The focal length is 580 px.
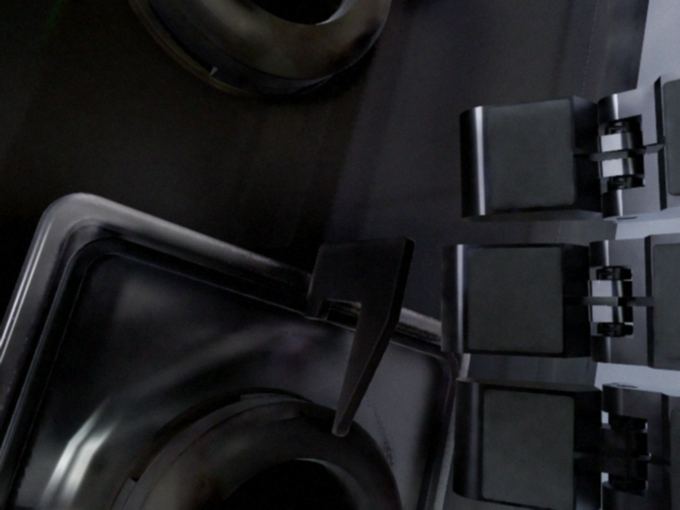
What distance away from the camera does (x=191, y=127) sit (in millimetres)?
220

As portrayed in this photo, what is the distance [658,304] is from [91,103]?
7.20 inches

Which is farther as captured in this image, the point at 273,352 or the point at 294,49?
the point at 273,352

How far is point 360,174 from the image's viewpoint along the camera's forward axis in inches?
10.43

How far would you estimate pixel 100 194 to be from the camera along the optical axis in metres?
0.200

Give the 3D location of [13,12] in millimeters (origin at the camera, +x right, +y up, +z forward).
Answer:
(-105, 78, 187)

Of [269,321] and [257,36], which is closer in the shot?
[257,36]

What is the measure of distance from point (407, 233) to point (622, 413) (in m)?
0.151

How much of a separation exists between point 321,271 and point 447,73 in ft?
0.449

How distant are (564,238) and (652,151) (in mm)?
236

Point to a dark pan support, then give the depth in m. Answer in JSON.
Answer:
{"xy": [365, 271], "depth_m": 0.209}

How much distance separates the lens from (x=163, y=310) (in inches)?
8.21

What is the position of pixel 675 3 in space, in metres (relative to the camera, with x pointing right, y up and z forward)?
(0.246, 0.184, 0.426)

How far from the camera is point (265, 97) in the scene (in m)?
0.236

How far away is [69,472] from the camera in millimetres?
186

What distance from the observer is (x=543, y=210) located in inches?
5.70

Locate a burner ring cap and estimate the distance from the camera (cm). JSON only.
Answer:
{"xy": [243, 34], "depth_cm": 19.7}

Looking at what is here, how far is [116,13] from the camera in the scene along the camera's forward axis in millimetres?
206

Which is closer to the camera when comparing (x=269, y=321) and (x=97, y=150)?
(x=97, y=150)
